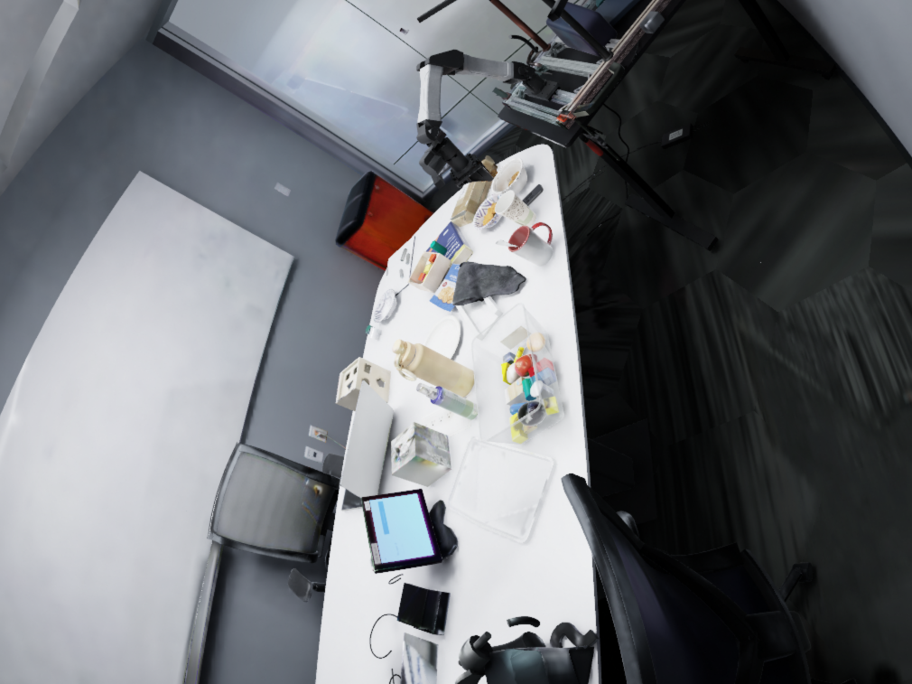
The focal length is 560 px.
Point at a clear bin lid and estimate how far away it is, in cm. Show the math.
Location: (513, 501)
Edges: (486, 528), (514, 447)
Size in the image = √((514 - 486)² + (528 - 447)²) = 86 px
True size ≈ 21.4 cm
Distance = focal length · true size / size in the image = 560 · 21.4 / 86 = 139.3 cm
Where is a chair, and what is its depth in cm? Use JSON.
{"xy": [279, 506], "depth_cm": 239.5}
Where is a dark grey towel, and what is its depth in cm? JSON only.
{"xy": [481, 285], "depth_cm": 175.5}
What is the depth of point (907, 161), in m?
1.588
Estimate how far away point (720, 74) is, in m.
2.547
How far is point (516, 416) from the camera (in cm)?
138.2
